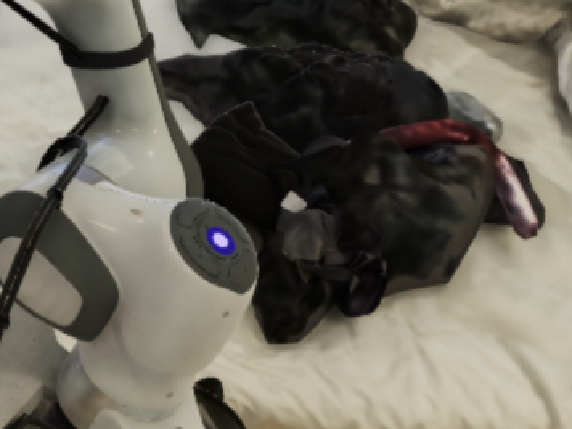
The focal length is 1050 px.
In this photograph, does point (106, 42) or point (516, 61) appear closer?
point (106, 42)

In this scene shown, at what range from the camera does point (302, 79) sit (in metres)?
1.43

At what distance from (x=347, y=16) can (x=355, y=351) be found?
0.63m

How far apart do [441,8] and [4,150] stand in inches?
31.89

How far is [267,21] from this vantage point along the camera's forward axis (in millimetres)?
1623

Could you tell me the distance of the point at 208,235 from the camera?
0.67 metres

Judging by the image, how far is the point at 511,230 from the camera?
1.43m

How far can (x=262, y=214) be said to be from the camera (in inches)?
47.95

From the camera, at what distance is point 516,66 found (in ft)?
5.73

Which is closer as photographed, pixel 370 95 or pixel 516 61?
pixel 370 95

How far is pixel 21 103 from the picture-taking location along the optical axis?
1400 mm

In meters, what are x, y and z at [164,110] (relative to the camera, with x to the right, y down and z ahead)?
(-0.089, -0.077, 0.772)

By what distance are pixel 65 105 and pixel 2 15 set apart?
222 millimetres

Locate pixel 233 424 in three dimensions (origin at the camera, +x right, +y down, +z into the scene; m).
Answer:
(-0.053, 0.213, 1.063)

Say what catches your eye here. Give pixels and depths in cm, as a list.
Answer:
- red curved tube (506, 175): 136.2 cm

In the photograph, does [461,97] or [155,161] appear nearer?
[155,161]

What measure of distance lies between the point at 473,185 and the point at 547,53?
0.59 metres

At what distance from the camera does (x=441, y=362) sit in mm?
1220
